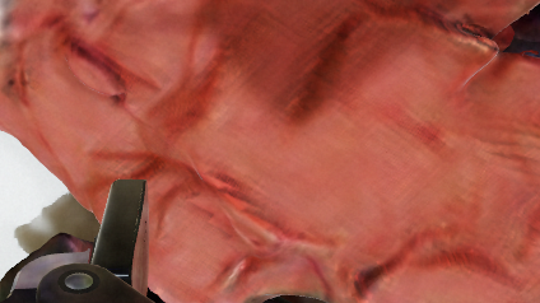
Tell me the sideways distance I'd have to cover to line up with the spot at (355, 133). (Unit: centimetres) A rough figure will do. Tell me briefly.
4 centimeters to the right, more or less.
From the wrist camera, does the spot at (406, 117) show up left or right of the gripper? Tell me briefly.
Going by the photo, right.
Could you estimate how far the spot at (406, 117) is from the camera? (Unit: centimetres) A rough figure will do. Tell me briefly.
The depth is 37 centimeters.
Give the horizontal offset in the image from the fingertips to the spot at (204, 182). (Unit: centimetres) A rough figure will do. Tell me briefly.
My estimate is 3 centimeters to the left.
